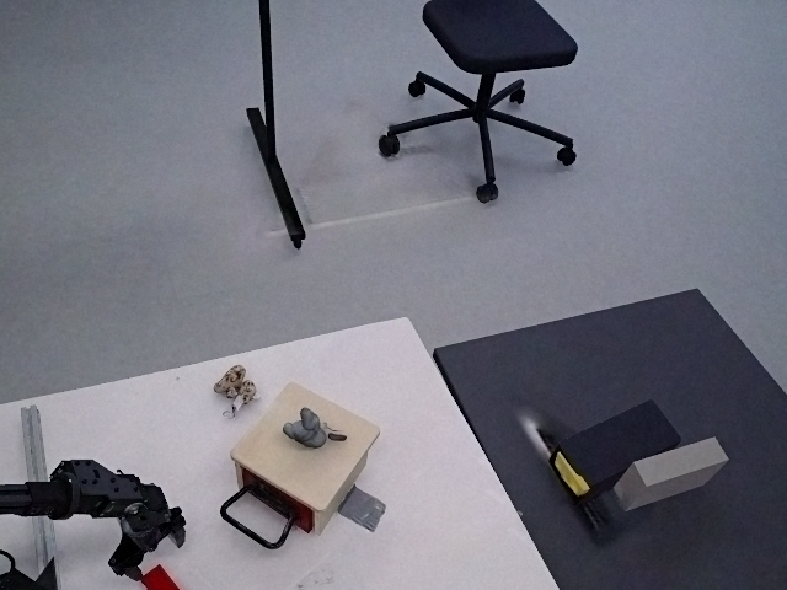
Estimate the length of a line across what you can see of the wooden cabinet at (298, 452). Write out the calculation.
True span ~ 17.2 cm
Edge pixels: (252, 425), (353, 484)
Span in the image = sqrt((353 - 252)**2 + (484 - 425)**2) = 117 px
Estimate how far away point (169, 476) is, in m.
0.974
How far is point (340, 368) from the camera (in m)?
1.125
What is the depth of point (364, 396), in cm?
109.5
